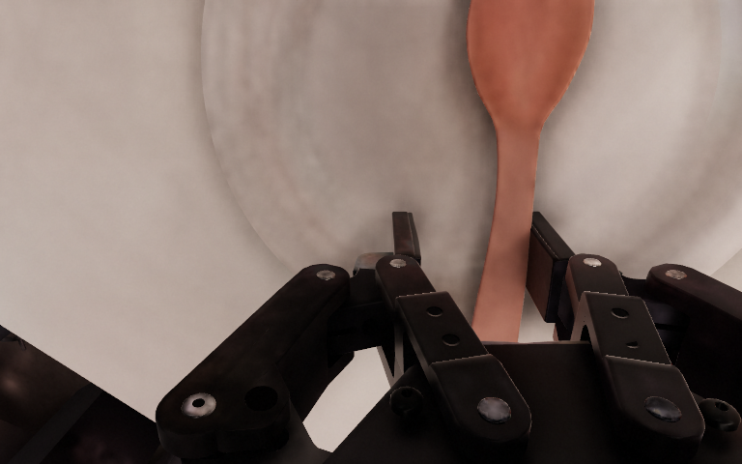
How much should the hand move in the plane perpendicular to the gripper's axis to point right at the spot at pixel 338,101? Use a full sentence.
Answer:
For a straight-on approach to the spot at pixel 338,101, shift the end effector 4.5 centimeters left and 4.4 centimeters up.
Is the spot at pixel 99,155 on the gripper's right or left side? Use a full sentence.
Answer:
To bring the tool in line with the spot at pixel 99,155, nudge it left.
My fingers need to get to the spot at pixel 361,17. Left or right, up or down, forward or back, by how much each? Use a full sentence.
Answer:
In the end effector's own frame, reaching the spot at pixel 361,17 takes a move of 3.7 centimeters left, 6.9 centimeters up and 0.8 centimeters forward.
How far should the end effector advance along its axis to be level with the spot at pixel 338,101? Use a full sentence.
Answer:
Looking down the gripper's axis, the fingertips are behind the spot at pixel 338,101 by 0.9 centimeters.
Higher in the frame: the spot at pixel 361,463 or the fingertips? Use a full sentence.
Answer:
The fingertips are higher in the frame.
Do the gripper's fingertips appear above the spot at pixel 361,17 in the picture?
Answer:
No.
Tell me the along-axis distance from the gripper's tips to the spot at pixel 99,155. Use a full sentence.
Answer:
The spot at pixel 99,155 lies ahead of the gripper tips, along the gripper axis, by 2.3 centimeters.
